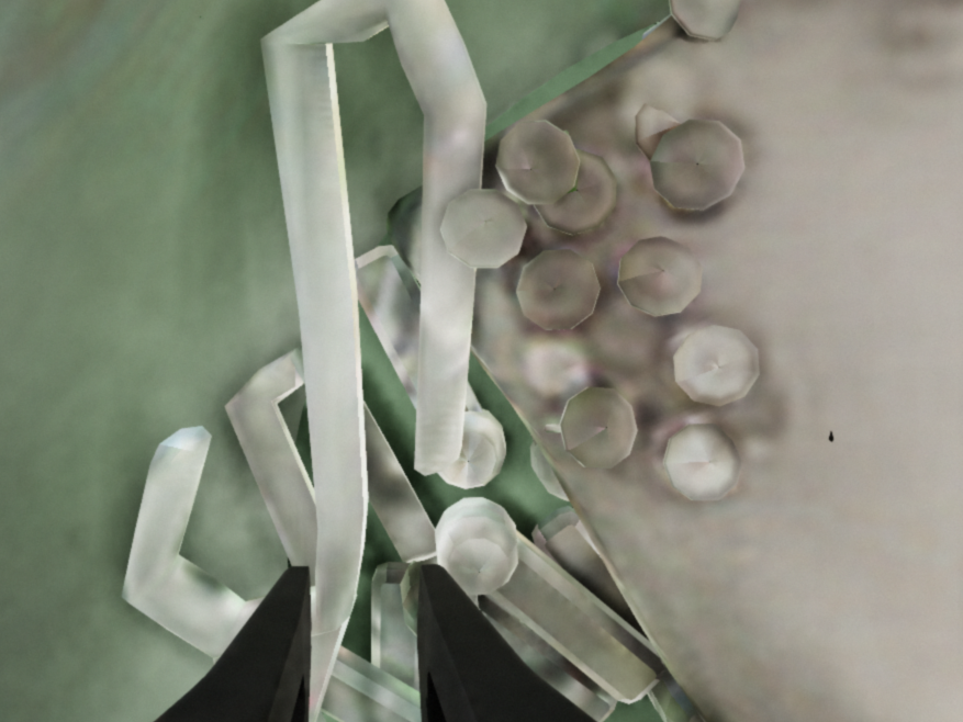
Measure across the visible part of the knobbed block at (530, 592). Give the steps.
Physical size ≈ 4.8 cm
Endpoints: (443, 513), (643, 695)
Apparent size = √((643 - 443)² + (695 - 513)²) = 270 px
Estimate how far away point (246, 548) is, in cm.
15.2
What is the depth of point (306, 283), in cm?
10.2
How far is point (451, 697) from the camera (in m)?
0.081
